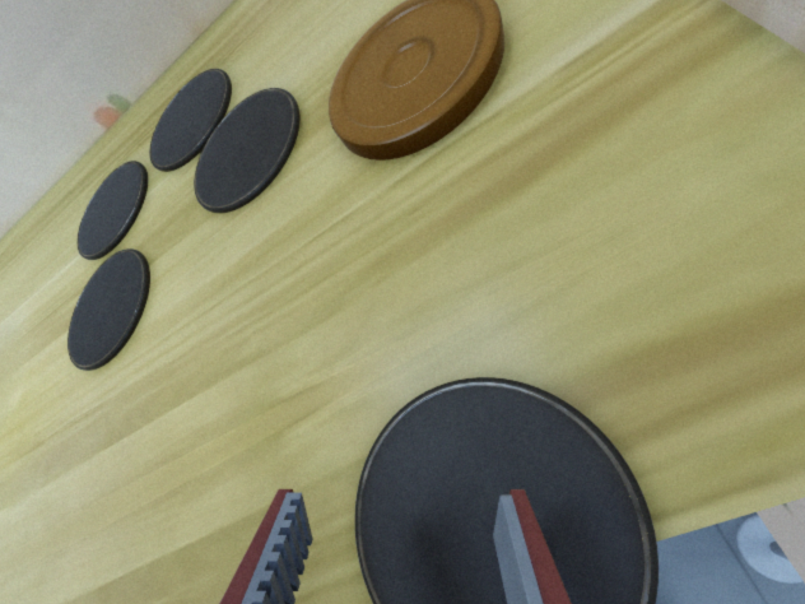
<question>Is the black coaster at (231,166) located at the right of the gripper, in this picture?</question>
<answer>No.</answer>
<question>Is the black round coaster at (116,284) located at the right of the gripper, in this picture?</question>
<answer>No.</answer>
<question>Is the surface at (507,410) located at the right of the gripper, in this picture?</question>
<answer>Yes.</answer>
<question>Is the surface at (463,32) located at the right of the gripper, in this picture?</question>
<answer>Yes.</answer>
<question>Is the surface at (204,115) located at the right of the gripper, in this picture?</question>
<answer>No.</answer>
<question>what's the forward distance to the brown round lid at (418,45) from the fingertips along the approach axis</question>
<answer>Around 19.9 centimetres to go.</answer>
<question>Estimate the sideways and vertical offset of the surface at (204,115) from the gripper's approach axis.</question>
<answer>Go 18.7 centimetres left and 13.1 centimetres up.</answer>
